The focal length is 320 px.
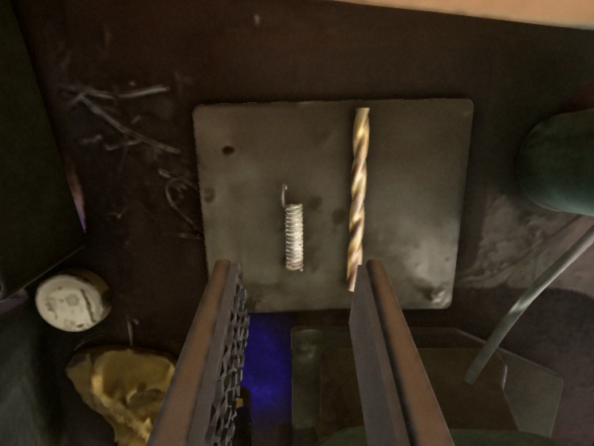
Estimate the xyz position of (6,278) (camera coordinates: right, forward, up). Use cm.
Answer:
(-14.6, 15.9, -2.8)

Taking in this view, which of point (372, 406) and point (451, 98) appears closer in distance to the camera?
point (372, 406)

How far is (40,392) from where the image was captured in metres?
0.250

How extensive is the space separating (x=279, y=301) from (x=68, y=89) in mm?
204

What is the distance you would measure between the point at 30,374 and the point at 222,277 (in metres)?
0.267

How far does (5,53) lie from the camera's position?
0.588 feet

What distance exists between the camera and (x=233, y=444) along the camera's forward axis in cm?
16.2

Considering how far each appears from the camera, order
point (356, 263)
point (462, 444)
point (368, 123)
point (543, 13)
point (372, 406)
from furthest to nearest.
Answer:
point (356, 263)
point (368, 123)
point (462, 444)
point (543, 13)
point (372, 406)

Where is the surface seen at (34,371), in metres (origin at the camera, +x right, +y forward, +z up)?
(-0.202, 0.244, -0.114)

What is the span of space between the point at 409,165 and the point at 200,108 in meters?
0.143

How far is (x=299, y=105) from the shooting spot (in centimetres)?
20.4

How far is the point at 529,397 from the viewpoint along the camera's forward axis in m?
0.259

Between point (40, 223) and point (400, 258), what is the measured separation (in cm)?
23.2

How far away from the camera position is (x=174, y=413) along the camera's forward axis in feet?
0.170

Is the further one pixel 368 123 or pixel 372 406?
pixel 368 123

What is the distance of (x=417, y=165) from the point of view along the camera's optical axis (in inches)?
8.42

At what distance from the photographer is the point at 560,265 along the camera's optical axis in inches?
8.29
